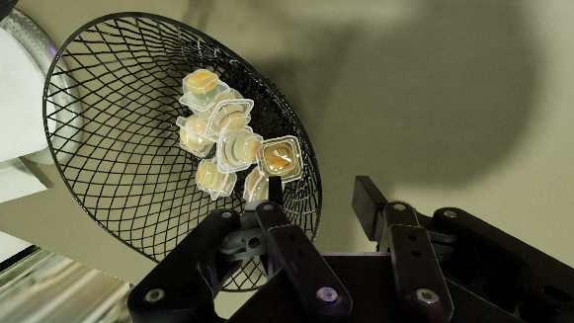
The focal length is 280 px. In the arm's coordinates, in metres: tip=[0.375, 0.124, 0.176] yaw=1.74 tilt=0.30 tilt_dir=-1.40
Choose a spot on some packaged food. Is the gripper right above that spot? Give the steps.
Packaged food: at (237, 148)
Going straight down, the gripper lands at: (331, 148)
Gap right in the image ≈ -0.074 m
Gap up in the image ≈ 0.006 m
Image right, in the arm's axes = (cos(yaw), sin(yaw)) = (cos(1.74), sin(1.74)) = (-0.168, 0.986)
Image up, in the arm's axes = (-sin(yaw), cos(yaw)) = (-0.986, -0.168)
Move = gap right × image right + gap up × image up = -0.074 × (-0.168, 0.986) + 0.006 × (-0.986, -0.168) = (0.007, -0.074) m
Goal = tip + move = (0.375, 0.124) + (0.007, -0.074) = (0.382, 0.050) m
Length of the move = √(0.007² + (-0.074)²) = 0.074 m
Lined up (within 0.02 m)? 0.074 ≥ 0.02, so no
